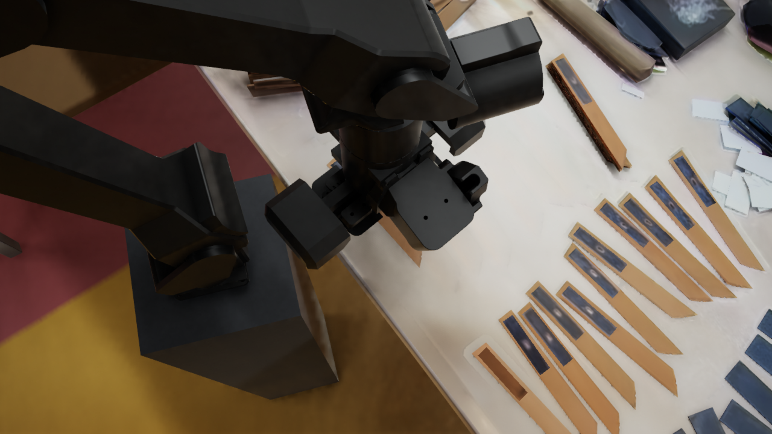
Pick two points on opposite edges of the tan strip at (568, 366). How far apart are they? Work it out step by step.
Real size ≈ 12.6 cm
Edges: (522, 308), (619, 428)
Apparent size = √((619 - 522)² + (428 - 308)²) = 154 px
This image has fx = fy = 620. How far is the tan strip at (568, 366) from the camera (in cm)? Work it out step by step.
Distance from the camera = focal length × real size / apparent size = 620 × 12.6 / 154 = 50.7 cm
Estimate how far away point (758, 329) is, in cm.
54.9
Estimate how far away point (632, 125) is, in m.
0.614
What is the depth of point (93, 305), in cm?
128.8
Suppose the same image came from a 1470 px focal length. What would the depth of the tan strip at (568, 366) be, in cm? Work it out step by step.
Distance from the camera = focal length × real size / apparent size = 1470 × 12.6 / 154 = 120.3 cm
